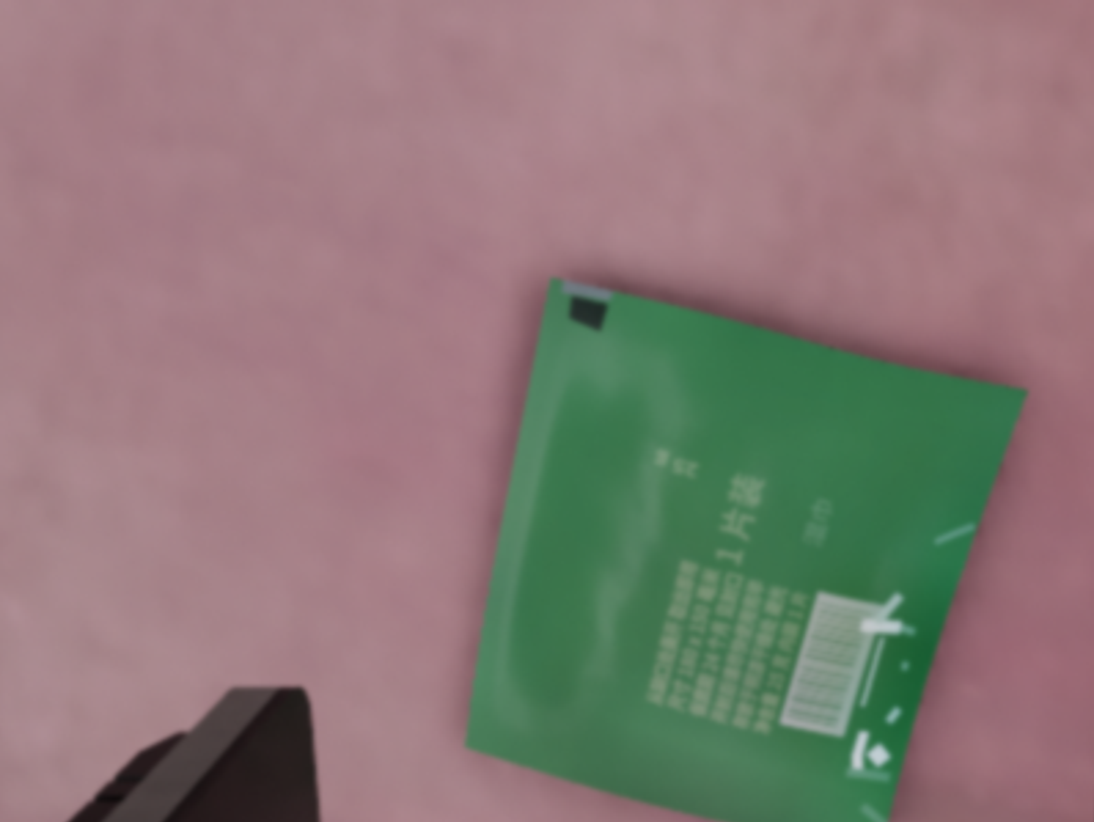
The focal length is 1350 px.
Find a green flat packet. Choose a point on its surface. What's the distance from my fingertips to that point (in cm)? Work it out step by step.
Where the fingertips would meet: pixel (709, 746), depth ≈ 15.2 cm
Green flat packet: pixel (729, 603), depth ≈ 24.6 cm
Forward = object depth - fingertip depth = 24.6 - 15.2 = 9.4 cm
Right of the fingertips ≈ 0.1 cm
Down from the fingertips ≈ -0.9 cm
Straight-line distance = √(forward² + right² + down²) = √(9.4² + 0.1² + (-0.9)²) = 9.4 cm
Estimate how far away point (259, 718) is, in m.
0.132
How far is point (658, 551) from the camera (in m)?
0.244
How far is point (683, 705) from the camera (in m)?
0.252
